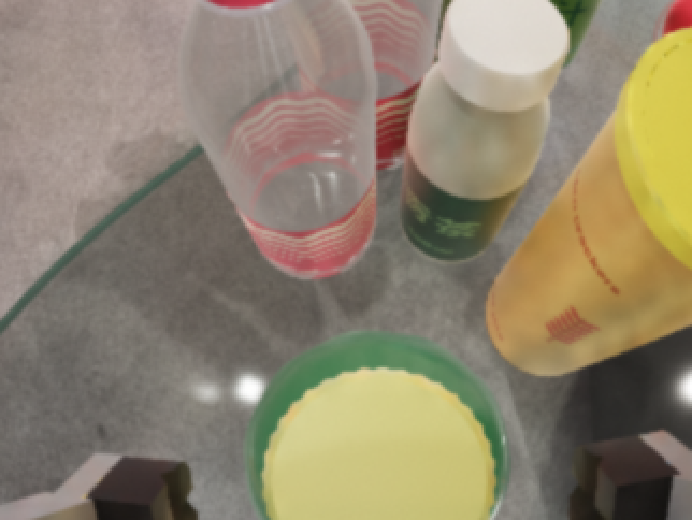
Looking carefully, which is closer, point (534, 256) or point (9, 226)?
point (534, 256)

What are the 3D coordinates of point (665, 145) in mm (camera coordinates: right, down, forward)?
(71, -24, 118)

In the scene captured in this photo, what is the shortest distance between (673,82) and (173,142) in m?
0.738

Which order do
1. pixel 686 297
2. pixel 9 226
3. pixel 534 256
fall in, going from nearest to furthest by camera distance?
pixel 686 297 < pixel 534 256 < pixel 9 226

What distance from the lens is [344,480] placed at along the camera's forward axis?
0.236 feet

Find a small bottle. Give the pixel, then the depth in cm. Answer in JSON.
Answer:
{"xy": [512, 31], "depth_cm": 16.5}

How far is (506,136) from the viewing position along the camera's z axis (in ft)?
0.633

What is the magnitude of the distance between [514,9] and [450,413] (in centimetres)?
14.0

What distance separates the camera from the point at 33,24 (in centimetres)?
86.7

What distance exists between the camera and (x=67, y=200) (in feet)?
2.502

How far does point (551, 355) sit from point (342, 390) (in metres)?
0.192

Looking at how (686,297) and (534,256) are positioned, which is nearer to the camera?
(686,297)

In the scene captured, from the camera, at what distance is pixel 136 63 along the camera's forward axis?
0.824 m

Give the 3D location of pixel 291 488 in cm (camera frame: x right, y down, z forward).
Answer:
(-0.7, 2.9, 7.2)

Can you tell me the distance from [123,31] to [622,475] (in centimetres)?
94.9

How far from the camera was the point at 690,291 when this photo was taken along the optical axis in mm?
130

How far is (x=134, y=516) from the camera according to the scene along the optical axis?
0.230 feet

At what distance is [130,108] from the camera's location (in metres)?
0.801
